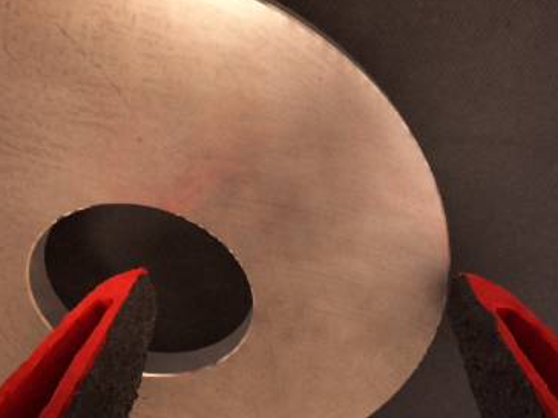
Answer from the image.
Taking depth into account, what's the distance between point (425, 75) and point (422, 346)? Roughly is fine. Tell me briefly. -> Roughly 7cm.
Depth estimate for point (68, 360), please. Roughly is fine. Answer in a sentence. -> Point (68, 360) sits about 8cm away.
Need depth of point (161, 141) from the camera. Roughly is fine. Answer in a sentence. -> That's 8cm.
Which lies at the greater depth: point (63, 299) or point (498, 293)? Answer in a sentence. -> Point (63, 299) is further away.
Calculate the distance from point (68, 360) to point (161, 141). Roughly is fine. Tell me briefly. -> Looks like 4cm.
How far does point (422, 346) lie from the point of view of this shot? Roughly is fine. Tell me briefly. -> Roughly 11cm.
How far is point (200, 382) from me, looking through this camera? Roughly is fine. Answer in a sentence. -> It's about 12cm away.
